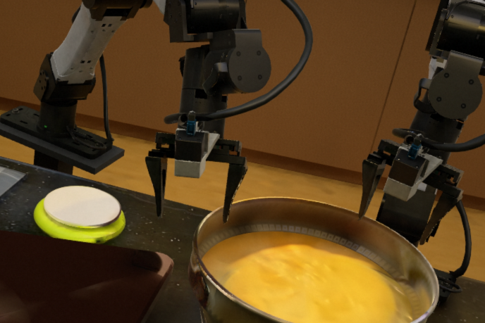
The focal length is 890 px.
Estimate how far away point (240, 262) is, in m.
1.154
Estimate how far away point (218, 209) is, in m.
1.164
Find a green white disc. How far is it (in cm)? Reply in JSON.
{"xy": [62, 206], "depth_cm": 132.1}
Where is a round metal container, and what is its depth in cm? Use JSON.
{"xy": [326, 291], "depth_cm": 112.8}
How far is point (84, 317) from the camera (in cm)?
106.0
